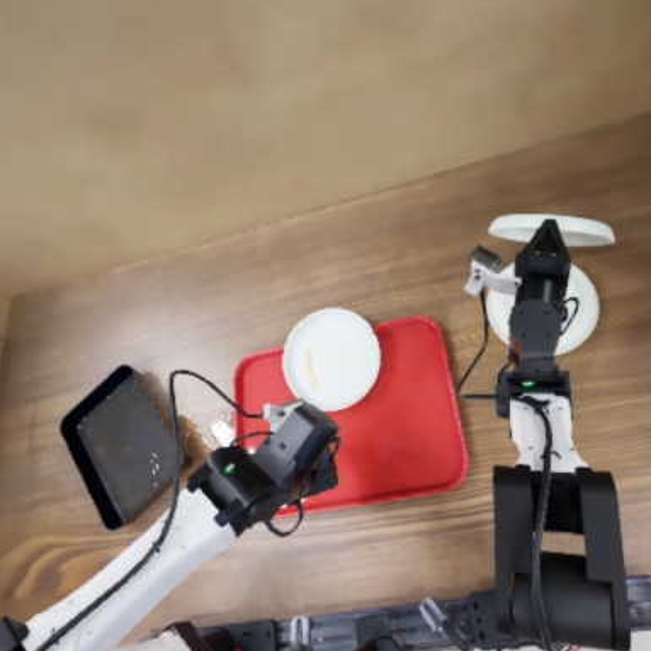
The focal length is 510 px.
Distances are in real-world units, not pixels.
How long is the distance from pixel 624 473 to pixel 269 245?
77.4 centimetres

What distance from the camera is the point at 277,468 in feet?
1.958

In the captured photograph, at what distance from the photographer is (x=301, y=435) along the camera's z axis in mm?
596

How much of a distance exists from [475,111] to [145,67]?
540mm

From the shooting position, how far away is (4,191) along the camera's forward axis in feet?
3.094

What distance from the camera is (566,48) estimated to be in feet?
2.443

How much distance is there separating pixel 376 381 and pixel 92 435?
1.955 feet

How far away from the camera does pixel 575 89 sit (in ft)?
2.707

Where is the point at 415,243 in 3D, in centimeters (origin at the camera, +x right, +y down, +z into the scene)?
(17.9, -16.2, 97.3)

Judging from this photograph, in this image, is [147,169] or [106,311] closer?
[147,169]

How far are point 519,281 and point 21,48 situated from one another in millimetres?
728

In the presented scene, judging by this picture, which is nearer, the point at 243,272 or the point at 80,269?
the point at 243,272

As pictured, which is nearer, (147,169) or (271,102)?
(271,102)

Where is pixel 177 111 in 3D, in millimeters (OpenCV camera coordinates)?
(-234, -343, 803)

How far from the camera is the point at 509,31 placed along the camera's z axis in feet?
2.326

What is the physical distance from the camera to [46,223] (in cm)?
104.3

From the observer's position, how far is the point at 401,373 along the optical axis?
0.901 metres

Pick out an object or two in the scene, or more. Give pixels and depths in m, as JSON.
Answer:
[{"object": "black container", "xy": [121, 434], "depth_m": 1.060}, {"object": "white plate", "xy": [507, 223], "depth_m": 0.710}]
